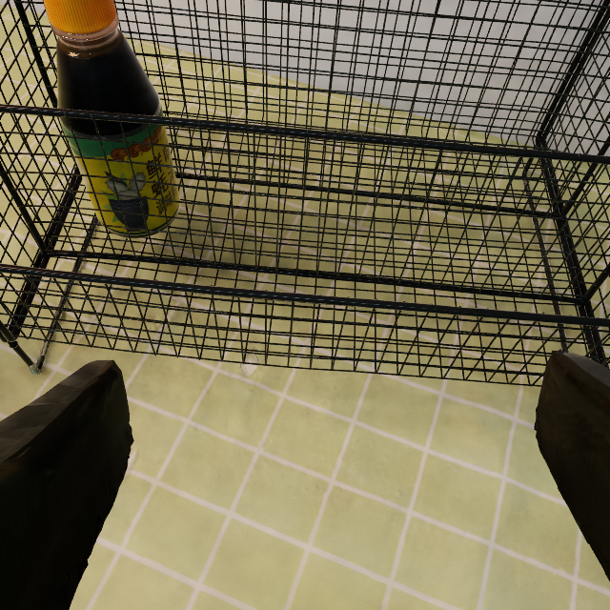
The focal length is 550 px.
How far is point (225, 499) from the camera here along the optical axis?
1.039ft

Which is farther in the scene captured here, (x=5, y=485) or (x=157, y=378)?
(x=157, y=378)

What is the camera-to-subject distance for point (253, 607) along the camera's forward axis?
0.945 ft

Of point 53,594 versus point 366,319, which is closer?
point 53,594

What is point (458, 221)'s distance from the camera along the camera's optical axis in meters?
0.45

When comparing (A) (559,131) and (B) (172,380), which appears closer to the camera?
(B) (172,380)

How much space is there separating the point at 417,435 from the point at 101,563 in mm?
194

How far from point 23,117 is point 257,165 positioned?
0.703 feet

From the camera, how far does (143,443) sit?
1.091 feet

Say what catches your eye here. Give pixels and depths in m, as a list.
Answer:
- black wire rack (592,327): 0.342 m

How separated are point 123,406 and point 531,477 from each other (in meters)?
0.29

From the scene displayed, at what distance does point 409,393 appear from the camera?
35.9 centimetres

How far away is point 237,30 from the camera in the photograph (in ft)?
1.70

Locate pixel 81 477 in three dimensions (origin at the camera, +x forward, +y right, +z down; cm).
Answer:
(9.4, -3.8, 3.0)

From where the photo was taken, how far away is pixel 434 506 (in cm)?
32.0

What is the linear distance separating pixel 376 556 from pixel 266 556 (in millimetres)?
60

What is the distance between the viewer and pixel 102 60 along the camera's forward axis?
0.885 ft

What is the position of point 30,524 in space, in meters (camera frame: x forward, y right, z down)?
(0.078, -0.039, 0.031)
